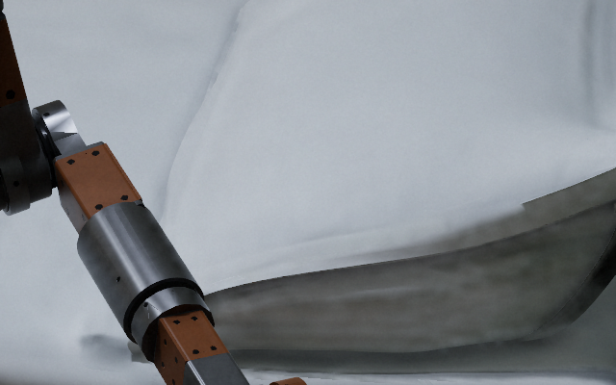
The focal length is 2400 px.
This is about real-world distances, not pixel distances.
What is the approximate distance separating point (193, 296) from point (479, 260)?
333 mm

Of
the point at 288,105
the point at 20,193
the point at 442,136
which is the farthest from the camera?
the point at 288,105

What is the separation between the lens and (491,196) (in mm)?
1794

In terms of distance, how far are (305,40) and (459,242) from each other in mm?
466

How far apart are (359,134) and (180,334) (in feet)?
1.619

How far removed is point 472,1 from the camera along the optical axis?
2.184m

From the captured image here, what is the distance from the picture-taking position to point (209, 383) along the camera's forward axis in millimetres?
1480

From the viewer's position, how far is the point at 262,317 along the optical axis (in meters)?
1.818

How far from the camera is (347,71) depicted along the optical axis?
2.114m

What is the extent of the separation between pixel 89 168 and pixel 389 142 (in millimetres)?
372

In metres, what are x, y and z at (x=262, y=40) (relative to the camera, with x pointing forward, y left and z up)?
(2.263, 0.043, 0.143)

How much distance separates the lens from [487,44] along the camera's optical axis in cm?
210.4

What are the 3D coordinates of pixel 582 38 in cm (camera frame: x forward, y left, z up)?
(213.2, -24.4, 13.7)

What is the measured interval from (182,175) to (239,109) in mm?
87

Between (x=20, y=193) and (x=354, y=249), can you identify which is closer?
(x=20, y=193)

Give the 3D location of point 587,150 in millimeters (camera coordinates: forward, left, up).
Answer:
(1836, -214, 32)

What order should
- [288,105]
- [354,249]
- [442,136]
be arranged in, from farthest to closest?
[288,105] > [442,136] > [354,249]

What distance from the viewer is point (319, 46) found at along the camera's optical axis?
2.183 meters

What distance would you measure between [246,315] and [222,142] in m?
0.281

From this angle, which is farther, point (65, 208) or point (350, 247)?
point (350, 247)

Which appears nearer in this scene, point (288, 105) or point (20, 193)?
point (20, 193)

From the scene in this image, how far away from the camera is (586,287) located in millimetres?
1822

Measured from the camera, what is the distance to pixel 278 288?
5.941ft
